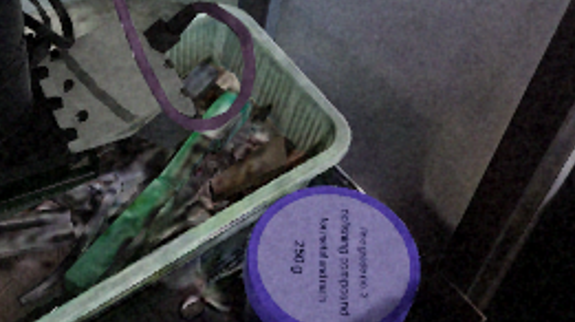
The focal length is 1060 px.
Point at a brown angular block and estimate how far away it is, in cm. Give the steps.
Position in the image: (236, 177)
Edge pixels: (209, 189), (286, 150)
Apparent size = √((286 - 209)² + (189 - 150)²) = 86 px
True size ≈ 5.4 cm
Distance from the camera = focal length × true size / apparent size = 1060 × 5.4 / 86 = 66.6 cm
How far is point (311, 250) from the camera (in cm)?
57.2
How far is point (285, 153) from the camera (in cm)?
65.2
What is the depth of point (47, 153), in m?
0.50
